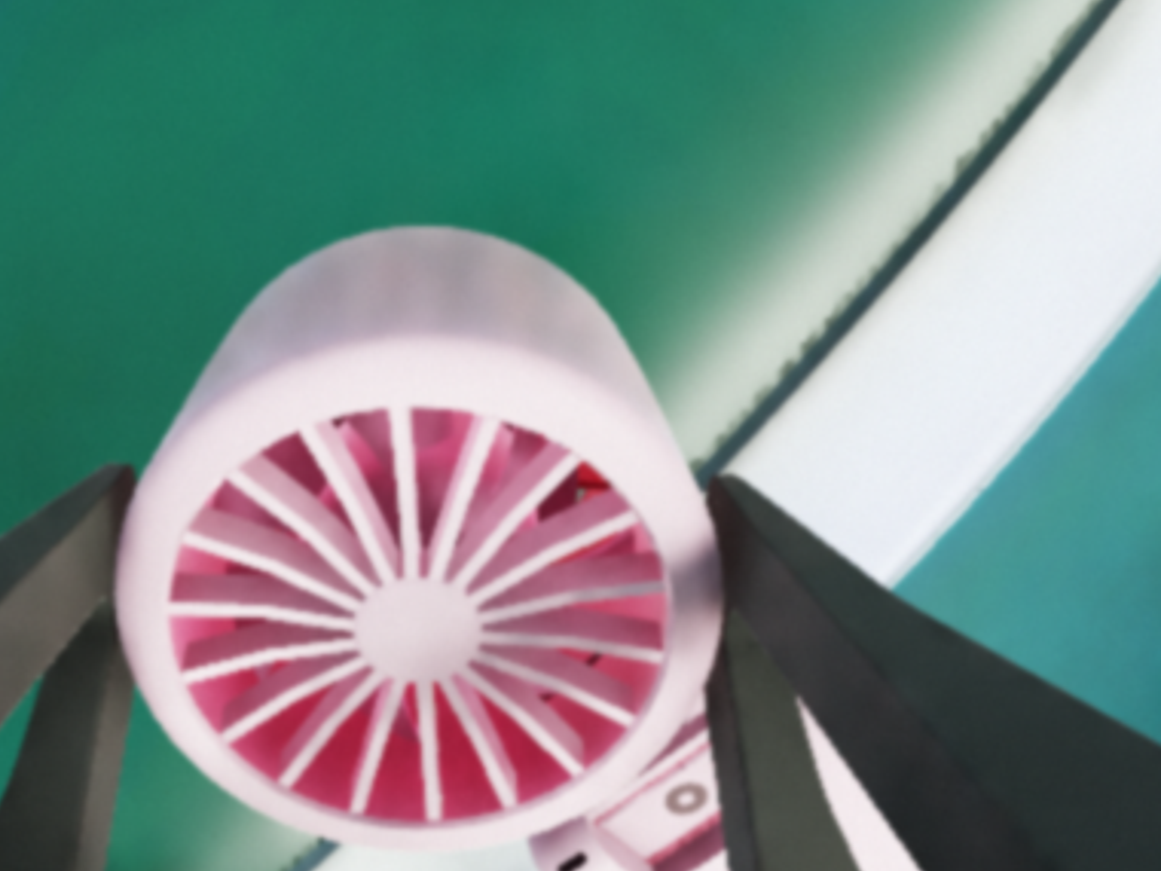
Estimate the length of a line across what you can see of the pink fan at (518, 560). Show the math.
True size ≈ 6.2 cm
Endpoints: (398, 852), (615, 327)
Size in the image = √((615 − 398)² + (852 − 327)²) = 568 px
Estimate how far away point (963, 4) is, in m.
0.245
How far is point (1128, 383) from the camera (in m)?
0.250
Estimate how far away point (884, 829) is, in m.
0.123
